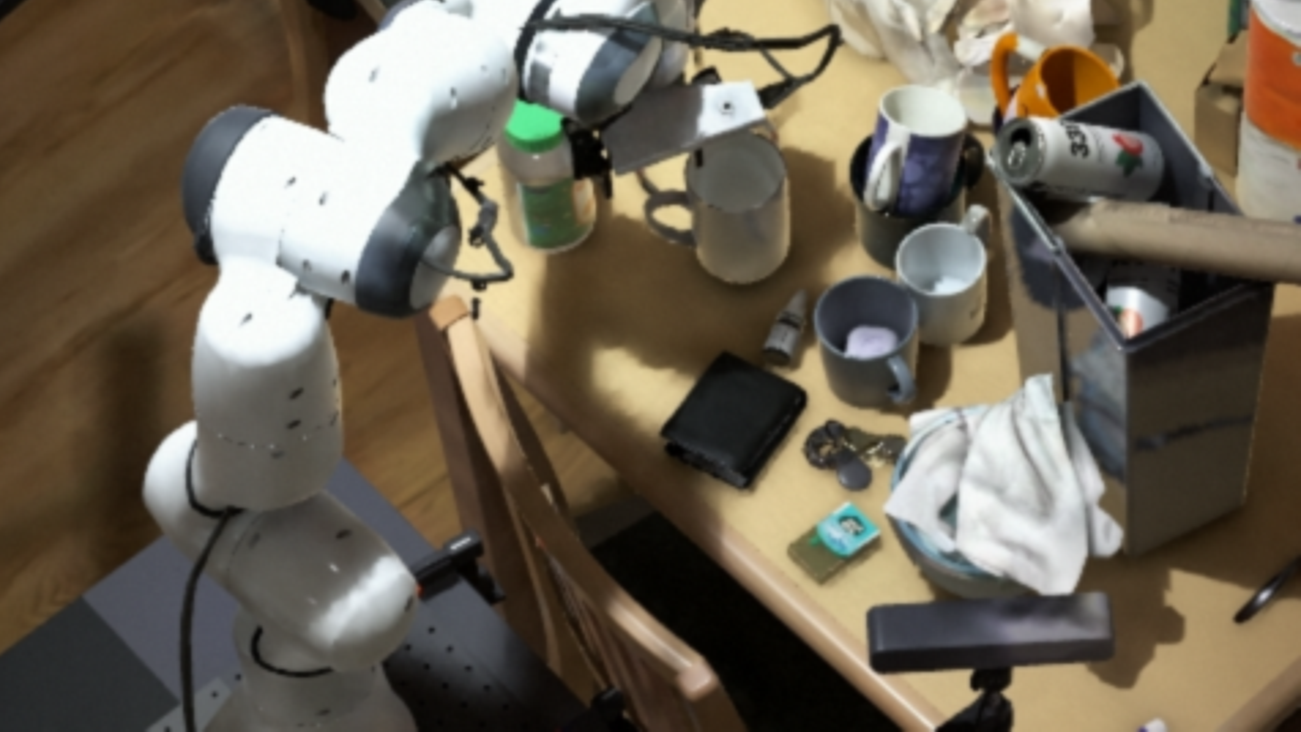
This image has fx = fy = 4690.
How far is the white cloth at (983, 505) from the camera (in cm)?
385.3
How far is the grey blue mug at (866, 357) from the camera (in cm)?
405.5
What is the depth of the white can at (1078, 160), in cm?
376.5
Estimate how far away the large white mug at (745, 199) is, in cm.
423.2
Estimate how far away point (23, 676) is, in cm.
404.4
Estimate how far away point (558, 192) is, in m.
4.112
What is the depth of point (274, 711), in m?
3.777
